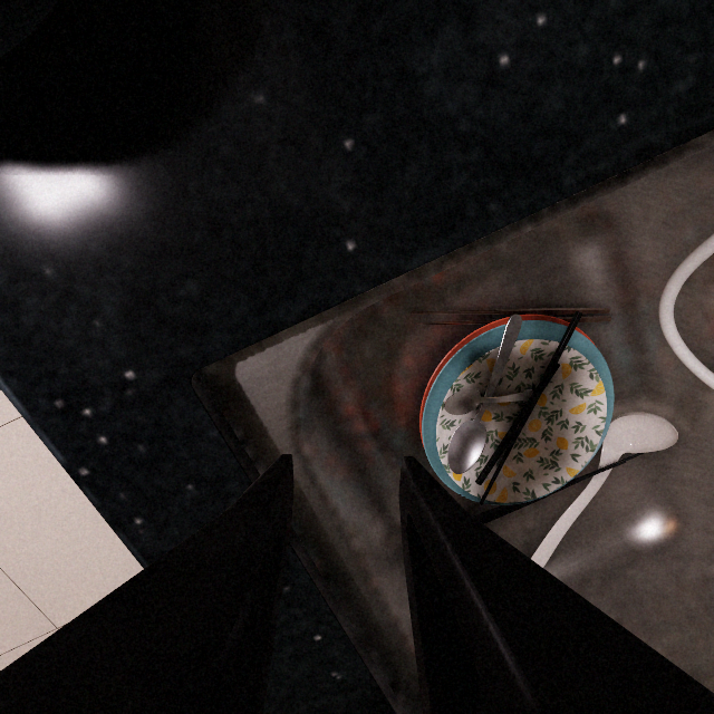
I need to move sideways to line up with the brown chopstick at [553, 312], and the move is nine inches to the right.
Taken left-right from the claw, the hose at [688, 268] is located eleven inches to the right.
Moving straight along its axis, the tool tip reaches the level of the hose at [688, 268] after nine inches.
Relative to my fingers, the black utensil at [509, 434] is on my right.
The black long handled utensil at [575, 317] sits fifteen inches from the gripper's fingertips.
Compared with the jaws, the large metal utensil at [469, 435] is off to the right.
